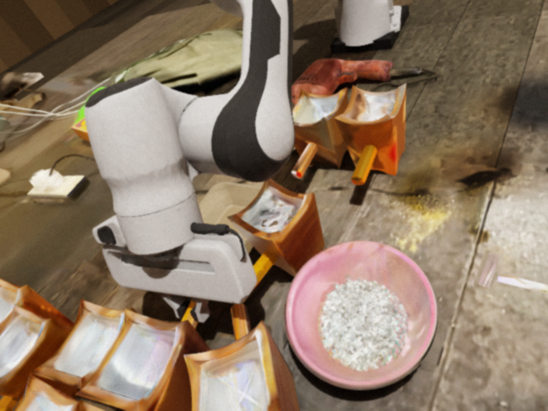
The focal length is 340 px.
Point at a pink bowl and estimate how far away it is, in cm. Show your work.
Pixel: (302, 337)
Edge pixels: (283, 315), (437, 315)
Apparent size = 437 - 283 = 154 px
Actual size ≈ 17.4 cm
Depth = focal length · actual size / apparent size = 340 · 17.4 / 154 = 38.4 cm
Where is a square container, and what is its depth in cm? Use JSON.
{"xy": [381, 128], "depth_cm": 52.2}
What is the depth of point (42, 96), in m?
1.60
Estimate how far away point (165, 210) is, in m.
0.36
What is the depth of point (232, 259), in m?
0.37
